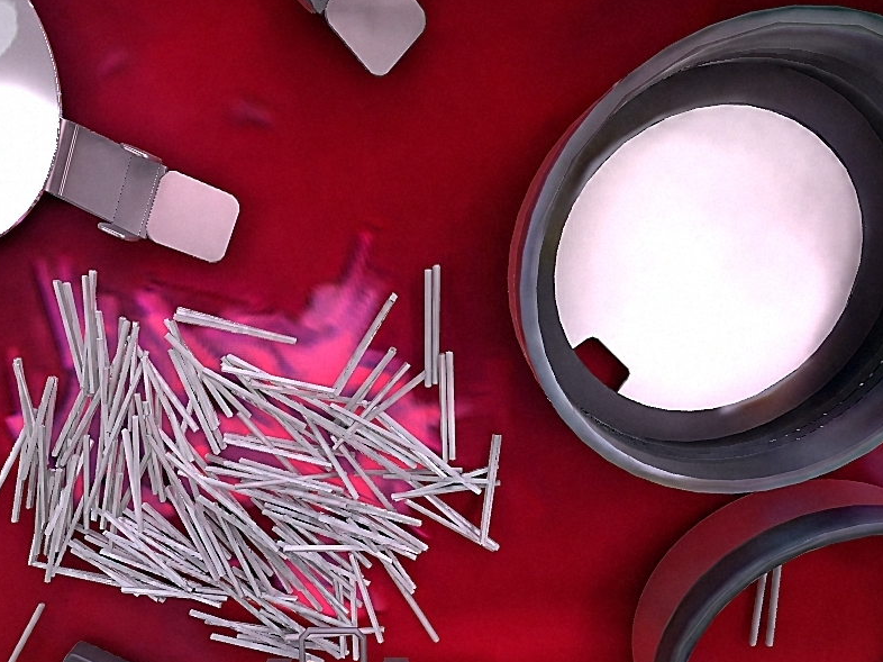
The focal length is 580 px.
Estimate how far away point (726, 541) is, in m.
0.11
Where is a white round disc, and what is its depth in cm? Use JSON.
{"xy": [810, 153], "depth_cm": 10.0}
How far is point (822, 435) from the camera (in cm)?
10.2
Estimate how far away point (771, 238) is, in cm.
10.4
